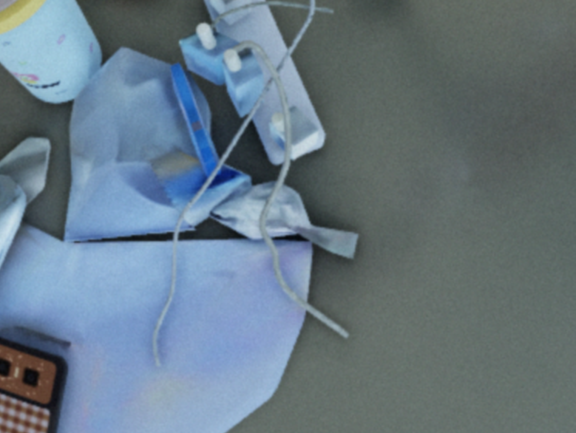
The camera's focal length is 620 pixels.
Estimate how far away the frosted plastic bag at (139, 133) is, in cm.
52.7
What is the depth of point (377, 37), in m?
0.574
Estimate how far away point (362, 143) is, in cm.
54.9
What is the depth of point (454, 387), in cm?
50.9
